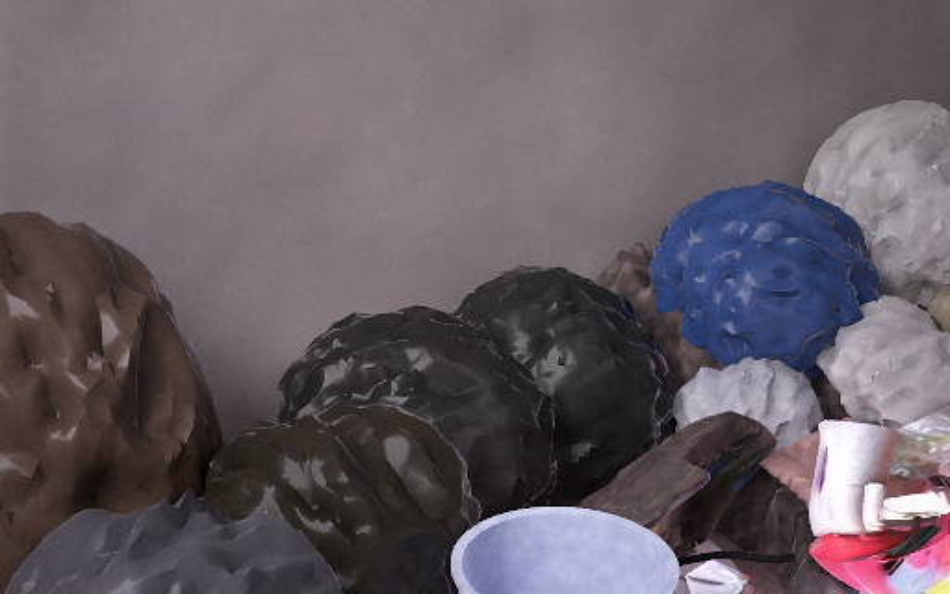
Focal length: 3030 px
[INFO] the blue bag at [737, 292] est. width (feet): 1.0
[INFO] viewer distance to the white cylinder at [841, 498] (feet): 12.9
